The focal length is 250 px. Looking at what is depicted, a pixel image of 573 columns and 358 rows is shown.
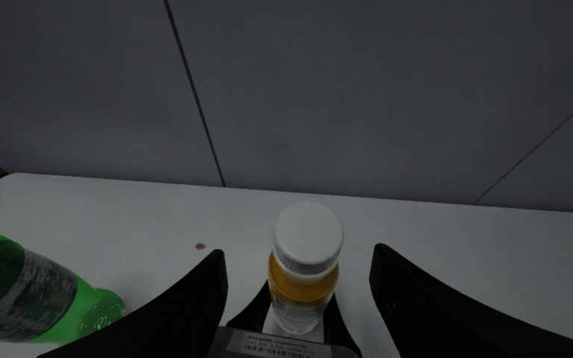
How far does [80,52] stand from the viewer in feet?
0.865

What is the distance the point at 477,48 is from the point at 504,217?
0.938 feet

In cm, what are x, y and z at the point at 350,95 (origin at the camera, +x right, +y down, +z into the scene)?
(6.8, -8.9, 27.2)

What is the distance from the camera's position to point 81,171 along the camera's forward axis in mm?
434

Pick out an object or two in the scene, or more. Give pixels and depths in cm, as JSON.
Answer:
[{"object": "orange juice bottle", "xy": [289, 296], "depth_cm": 16.2}]

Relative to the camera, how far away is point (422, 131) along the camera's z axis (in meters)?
0.300

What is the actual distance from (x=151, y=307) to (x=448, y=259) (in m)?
0.382

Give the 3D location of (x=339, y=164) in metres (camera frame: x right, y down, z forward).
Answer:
(0.074, -0.021, 0.359)

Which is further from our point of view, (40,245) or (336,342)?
(40,245)

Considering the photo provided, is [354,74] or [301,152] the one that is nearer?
[354,74]

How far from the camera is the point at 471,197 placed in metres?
0.389

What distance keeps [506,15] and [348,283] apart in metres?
0.307

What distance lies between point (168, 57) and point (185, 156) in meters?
0.154

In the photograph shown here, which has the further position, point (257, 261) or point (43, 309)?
point (257, 261)

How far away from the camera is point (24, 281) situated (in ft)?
0.596

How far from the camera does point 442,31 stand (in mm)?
215

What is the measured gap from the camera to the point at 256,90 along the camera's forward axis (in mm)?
279

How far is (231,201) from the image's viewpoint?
0.406 meters
